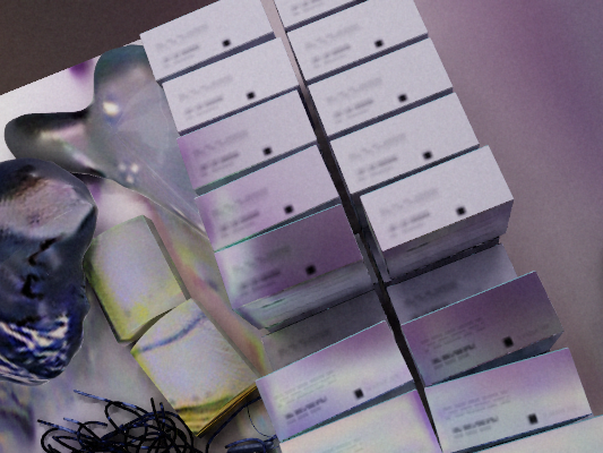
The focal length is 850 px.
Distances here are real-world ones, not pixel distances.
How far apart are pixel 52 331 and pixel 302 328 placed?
0.231 meters

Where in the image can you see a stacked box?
(258, 197)

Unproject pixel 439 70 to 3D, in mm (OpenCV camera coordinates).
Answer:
(104, -118, 637)

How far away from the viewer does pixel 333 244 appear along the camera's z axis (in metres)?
0.613

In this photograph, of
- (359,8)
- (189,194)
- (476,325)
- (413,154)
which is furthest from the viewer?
(189,194)

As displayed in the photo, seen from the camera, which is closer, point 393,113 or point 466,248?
point 393,113

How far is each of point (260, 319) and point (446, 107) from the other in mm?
217

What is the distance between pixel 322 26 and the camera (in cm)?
66.4

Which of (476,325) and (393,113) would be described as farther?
(393,113)

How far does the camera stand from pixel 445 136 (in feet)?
2.040

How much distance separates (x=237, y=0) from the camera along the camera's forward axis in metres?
0.684

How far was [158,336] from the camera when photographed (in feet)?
2.502

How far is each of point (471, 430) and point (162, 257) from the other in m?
0.357

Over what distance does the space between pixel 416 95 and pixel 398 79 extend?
19 mm

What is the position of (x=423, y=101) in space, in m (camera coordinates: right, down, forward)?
(0.092, -0.094, 0.637)

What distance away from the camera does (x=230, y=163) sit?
2.114ft

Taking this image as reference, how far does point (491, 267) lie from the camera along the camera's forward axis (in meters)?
0.678

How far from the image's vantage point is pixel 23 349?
748 millimetres
